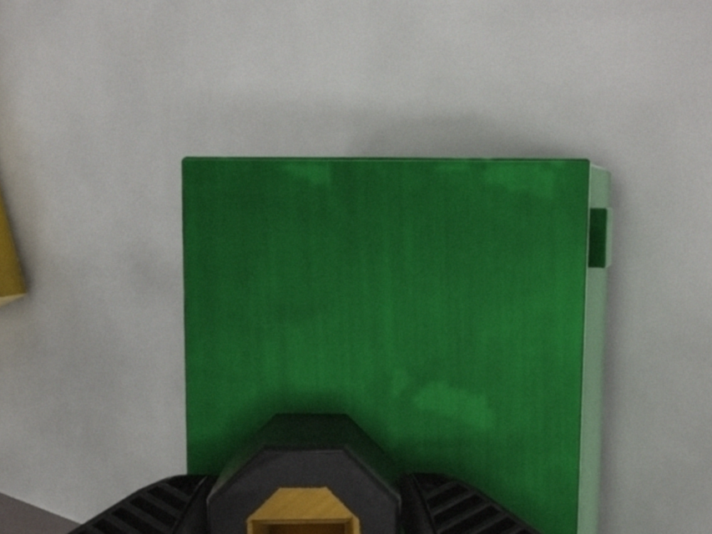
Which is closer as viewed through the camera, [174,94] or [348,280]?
[348,280]

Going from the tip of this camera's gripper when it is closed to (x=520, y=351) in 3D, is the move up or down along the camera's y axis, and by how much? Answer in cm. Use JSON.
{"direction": "up", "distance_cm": 2.0}

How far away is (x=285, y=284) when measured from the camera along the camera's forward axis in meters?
0.111

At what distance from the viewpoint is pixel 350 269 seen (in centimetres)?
11.1

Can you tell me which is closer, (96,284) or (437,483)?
(437,483)

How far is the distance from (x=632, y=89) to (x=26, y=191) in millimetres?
193

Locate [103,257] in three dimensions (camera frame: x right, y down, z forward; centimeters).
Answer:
(-8.0, -0.3, 21.6)

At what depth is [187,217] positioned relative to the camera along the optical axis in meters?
0.110

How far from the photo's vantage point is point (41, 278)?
0.760 ft

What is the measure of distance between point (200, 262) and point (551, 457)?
0.217ft

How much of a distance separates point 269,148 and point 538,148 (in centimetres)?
7.2

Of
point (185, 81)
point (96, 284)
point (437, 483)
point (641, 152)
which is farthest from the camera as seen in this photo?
point (96, 284)

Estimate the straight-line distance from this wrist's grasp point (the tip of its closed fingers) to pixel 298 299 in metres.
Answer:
0.029

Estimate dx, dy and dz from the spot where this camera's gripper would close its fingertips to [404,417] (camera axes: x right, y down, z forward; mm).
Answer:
(15, -9, 3)

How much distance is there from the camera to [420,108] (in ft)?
0.524

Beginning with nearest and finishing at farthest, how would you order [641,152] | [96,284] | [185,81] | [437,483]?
[437,483], [641,152], [185,81], [96,284]

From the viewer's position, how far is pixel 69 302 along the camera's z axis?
0.226 metres

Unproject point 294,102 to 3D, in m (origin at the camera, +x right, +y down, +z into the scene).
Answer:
(-0.016, -0.043, 0.177)

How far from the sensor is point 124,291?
0.697 feet

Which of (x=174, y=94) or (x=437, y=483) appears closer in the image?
(x=437, y=483)

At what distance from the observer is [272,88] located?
0.180m

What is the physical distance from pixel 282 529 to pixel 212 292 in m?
0.039

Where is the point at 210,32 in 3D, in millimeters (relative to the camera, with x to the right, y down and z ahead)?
(-40, -65, 188)

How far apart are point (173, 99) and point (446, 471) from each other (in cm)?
13.5

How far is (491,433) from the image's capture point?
11.3cm

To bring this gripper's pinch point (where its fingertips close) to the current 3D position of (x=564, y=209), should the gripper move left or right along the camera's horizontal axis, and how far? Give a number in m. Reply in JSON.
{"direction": "right", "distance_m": 0.041}
